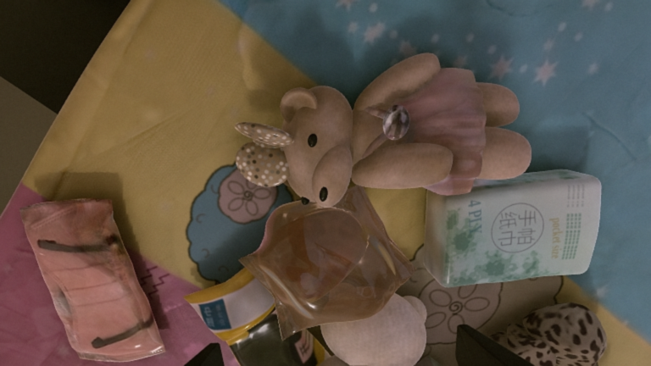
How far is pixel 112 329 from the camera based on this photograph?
0.17 meters

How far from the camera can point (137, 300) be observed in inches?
6.58

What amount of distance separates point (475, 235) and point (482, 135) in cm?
5.2

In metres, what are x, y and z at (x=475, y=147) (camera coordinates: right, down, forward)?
(0.059, -0.014, 0.119)

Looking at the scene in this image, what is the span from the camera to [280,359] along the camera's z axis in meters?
0.17

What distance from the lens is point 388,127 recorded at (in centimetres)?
12.5

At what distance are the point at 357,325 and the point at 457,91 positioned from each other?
0.12m

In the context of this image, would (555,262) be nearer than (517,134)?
No

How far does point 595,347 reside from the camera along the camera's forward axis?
16.6 cm

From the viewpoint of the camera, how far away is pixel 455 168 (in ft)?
0.40

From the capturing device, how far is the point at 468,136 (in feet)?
0.39

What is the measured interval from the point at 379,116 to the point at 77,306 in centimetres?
18.5

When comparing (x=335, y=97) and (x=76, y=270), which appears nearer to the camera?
(x=335, y=97)

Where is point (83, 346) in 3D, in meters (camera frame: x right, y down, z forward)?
(-0.137, 0.093, 0.171)

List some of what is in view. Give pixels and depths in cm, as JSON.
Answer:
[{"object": "pink packet", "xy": [100, 289], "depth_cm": 16.0}, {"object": "beige teddy bear", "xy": [403, 138], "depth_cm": 12.8}, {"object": "translucent brown packet", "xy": [316, 275], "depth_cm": 11.5}, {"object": "pocket tissue pack", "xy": [474, 224], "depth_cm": 14.4}]

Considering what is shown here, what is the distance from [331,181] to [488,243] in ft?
0.29

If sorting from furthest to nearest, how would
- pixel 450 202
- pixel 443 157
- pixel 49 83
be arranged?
pixel 49 83 > pixel 450 202 > pixel 443 157

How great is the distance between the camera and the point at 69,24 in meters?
0.59
